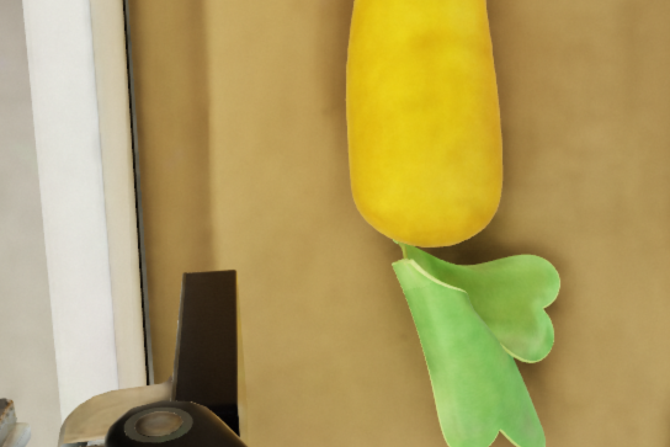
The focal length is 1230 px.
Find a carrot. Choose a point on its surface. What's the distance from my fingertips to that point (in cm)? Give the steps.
Where the fingertips would meet: at (453, 295), depth ~ 17.2 cm
Carrot: at (458, 313), depth ~ 28.7 cm
Forward = object depth - fingertip depth = 28.7 - 17.2 = 11.5 cm
Right of the fingertips ~ 1.5 cm
Down from the fingertips ~ 1.5 cm
Straight-line distance = sqrt(forward**2 + right**2 + down**2) = sqrt(11.5**2 + 1.5**2 + 1.5**2) = 11.7 cm
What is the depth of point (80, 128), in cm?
23.1
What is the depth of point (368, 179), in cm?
27.9
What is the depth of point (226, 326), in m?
0.146
